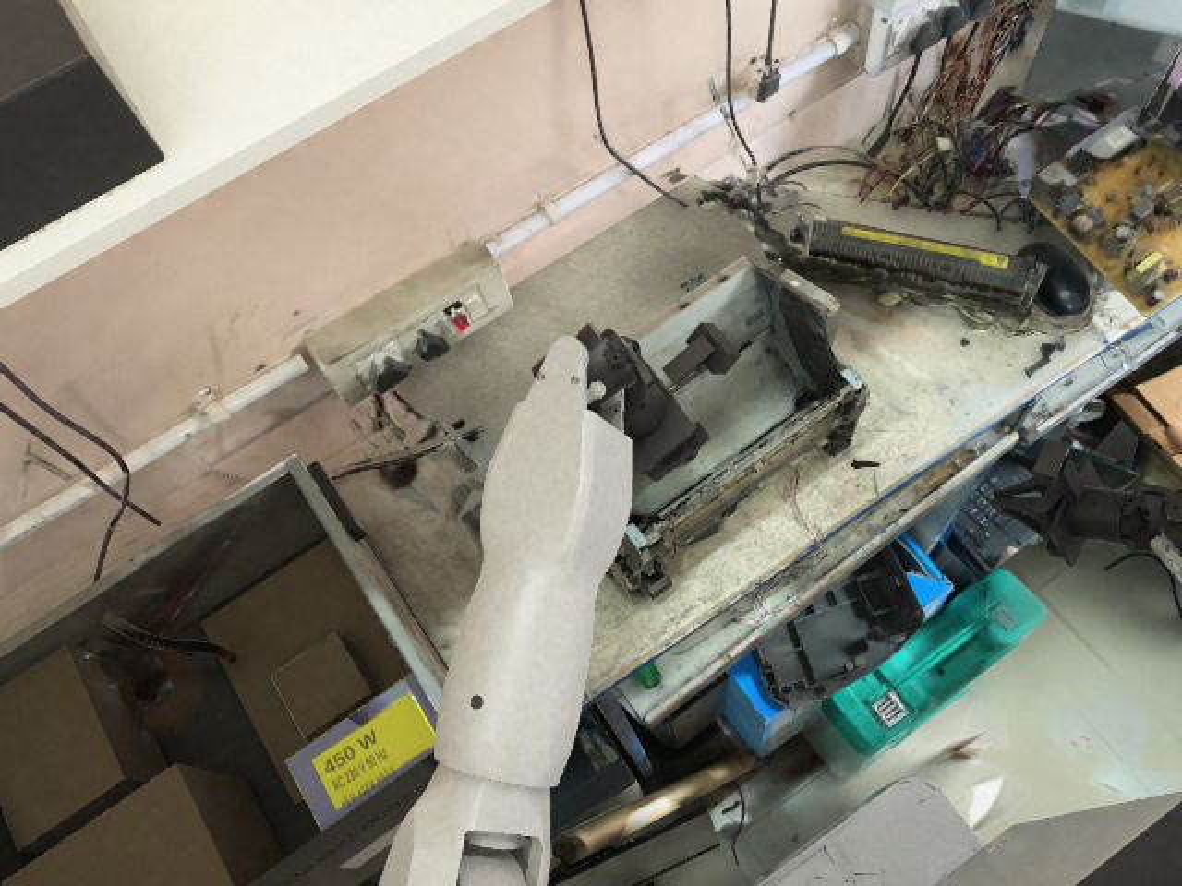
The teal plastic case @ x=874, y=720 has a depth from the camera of 1.49 meters.
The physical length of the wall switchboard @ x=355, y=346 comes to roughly 0.23 meters.
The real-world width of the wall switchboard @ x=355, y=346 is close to 0.10 meters.
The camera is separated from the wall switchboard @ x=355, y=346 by 1.07 meters.
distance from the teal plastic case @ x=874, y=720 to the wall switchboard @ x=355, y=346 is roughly 0.97 meters
